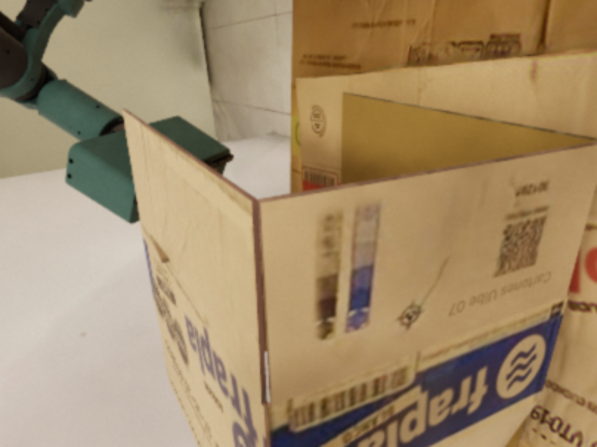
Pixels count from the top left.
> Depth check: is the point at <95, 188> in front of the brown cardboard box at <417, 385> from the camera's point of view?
no
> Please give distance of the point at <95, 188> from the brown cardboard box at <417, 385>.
31.8 cm
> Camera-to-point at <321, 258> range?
16.7 cm
